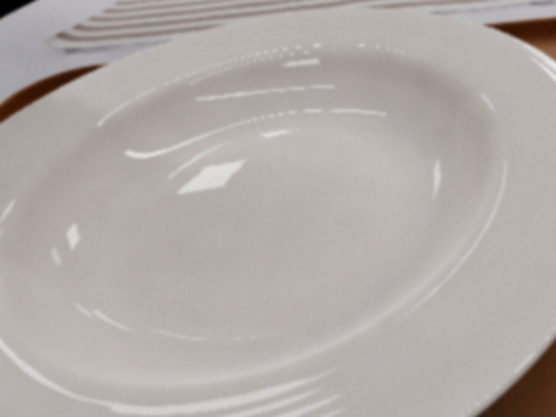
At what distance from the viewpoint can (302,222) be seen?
15.1 cm

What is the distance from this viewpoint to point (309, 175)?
16.9cm

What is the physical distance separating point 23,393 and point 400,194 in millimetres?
111

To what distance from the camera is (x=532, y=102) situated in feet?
0.41

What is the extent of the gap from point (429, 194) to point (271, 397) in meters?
0.09

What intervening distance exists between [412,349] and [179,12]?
400 mm

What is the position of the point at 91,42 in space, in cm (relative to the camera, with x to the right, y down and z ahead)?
(-13.8, -13.2, 39.6)

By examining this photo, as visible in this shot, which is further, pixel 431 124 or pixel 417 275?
pixel 431 124

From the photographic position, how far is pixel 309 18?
0.22 meters

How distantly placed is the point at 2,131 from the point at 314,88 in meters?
0.12

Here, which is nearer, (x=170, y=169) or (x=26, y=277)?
(x=26, y=277)

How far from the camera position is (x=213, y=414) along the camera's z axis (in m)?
0.09

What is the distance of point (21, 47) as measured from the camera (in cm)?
43.1

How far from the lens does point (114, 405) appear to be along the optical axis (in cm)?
9.6

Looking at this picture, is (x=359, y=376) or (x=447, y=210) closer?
(x=359, y=376)

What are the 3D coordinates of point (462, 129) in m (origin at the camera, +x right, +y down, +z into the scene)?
(0.065, -0.027, 0.147)

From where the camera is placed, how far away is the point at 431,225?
5.26 inches
